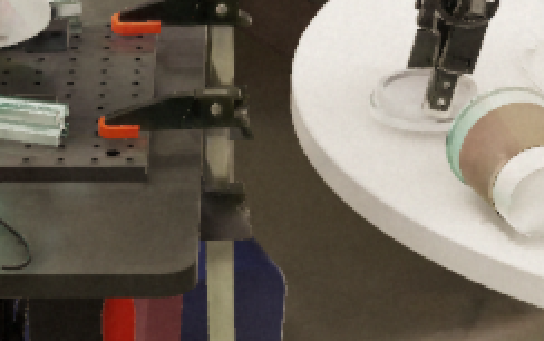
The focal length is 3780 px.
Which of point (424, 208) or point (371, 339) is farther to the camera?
point (371, 339)

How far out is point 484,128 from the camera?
2.695m

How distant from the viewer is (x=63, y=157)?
9.106 ft

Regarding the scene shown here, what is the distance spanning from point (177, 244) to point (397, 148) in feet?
0.787

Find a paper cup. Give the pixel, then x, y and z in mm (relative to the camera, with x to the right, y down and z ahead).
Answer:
(542, 186), at (191, 11, 2664)

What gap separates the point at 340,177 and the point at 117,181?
0.547 ft

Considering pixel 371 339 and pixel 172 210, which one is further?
pixel 371 339

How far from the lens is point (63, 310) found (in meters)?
2.936

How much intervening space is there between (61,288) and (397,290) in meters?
1.761

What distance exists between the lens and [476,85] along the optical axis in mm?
2878

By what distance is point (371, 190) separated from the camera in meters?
2.753

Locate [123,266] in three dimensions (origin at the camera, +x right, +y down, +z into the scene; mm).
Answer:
(-103, 67, 2626)

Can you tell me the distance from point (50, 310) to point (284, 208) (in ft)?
5.372

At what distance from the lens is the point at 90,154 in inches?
109.41

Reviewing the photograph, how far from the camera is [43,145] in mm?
2795

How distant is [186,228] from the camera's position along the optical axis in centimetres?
268.6

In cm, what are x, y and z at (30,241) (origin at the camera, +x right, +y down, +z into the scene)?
(-17.1, 5.0, 266.5)
